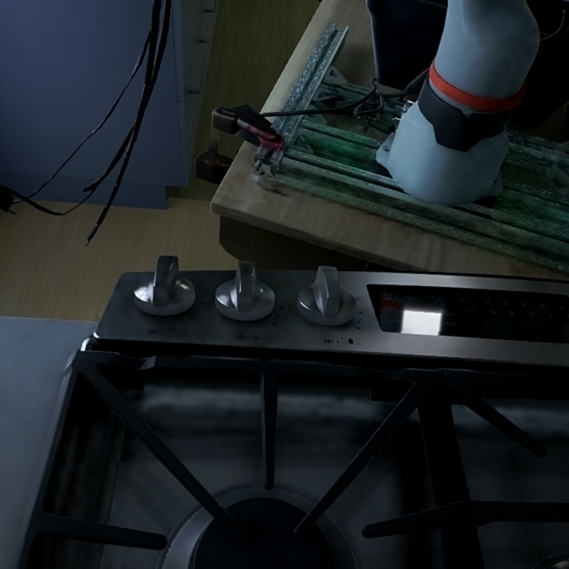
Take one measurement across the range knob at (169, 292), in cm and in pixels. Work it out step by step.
Physical size ~ 4.3 cm
Edges: (150, 276), (188, 307)
Size in pixels = sqrt((188 - 150)**2 + (307 - 276)**2) = 49 px
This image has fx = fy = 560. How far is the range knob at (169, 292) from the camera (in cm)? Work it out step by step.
Distance = focal length * physical size / size in pixels = 560 * 4.3 / 49 = 49.1 cm
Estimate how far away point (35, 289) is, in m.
1.593
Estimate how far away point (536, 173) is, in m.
0.914
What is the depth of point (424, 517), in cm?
35.6
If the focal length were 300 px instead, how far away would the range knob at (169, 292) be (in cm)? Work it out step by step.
Distance = focal length * physical size / size in pixels = 300 * 4.3 / 49 = 26.3 cm
